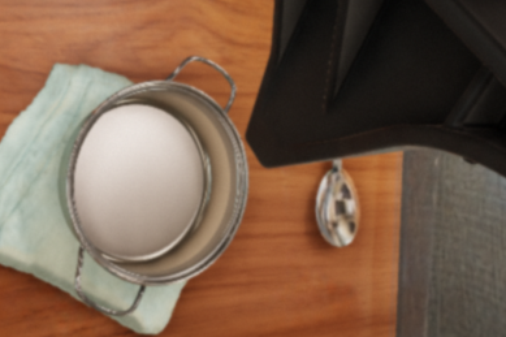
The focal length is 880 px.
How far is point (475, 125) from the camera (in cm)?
15.0
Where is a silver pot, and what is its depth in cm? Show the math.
Position in the image: (164, 223)
Edges: (136, 83), (173, 283)
Size in pixels = √((173 - 136)² + (283 - 83)²) = 203 px
Physical size ≈ 9.9 cm
Depth = focal length × physical size / size in pixels = 880 × 9.9 / 203 = 42.9 cm
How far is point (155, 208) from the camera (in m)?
0.455
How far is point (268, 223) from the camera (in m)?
0.510
